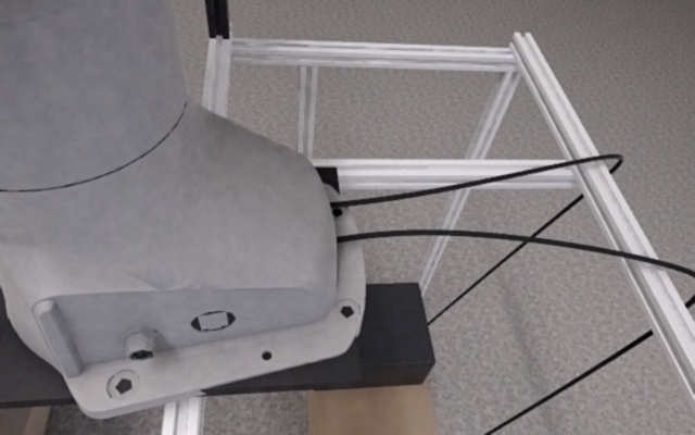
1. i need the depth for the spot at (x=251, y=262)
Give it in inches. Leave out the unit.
9.8
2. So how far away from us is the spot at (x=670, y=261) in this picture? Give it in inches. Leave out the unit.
50.5
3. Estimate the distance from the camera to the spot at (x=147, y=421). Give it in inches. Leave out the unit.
36.2
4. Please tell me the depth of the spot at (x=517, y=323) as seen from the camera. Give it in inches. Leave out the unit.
44.3
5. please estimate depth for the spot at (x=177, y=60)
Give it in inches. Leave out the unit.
8.0
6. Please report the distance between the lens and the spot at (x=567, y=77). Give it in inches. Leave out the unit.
68.9
